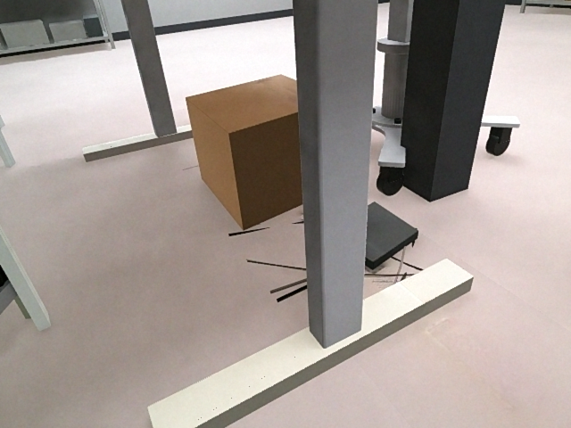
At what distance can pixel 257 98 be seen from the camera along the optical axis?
43.77 inches

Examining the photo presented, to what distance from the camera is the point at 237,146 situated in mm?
930

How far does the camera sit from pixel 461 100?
0.972 m

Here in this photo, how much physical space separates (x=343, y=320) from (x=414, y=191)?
1.995 ft

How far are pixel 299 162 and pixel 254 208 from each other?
0.558 ft

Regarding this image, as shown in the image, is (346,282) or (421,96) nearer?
(346,282)

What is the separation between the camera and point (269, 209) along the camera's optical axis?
1.070m

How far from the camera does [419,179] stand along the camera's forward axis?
3.642 feet

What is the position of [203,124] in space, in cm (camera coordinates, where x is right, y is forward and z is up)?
(-21.8, 107.2, 24.0)

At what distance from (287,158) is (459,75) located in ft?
1.476

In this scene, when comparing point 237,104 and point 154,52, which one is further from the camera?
point 154,52

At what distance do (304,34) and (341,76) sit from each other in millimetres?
59

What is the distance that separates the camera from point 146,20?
1.373 metres

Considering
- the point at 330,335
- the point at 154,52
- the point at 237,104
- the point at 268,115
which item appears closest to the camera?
the point at 330,335

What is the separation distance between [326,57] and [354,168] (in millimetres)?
147

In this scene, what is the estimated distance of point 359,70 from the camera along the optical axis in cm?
45.2

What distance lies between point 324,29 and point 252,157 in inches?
22.61

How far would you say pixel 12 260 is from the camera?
71.5cm

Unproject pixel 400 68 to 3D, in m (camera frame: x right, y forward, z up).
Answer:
(0.346, 1.210, 0.441)

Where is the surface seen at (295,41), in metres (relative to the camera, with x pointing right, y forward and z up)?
(0.011, 0.446, 0.192)

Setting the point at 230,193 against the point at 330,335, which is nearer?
the point at 330,335

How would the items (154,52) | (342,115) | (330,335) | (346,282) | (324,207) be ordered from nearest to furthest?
(342,115) < (324,207) < (346,282) < (330,335) < (154,52)

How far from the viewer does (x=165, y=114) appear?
1.545m
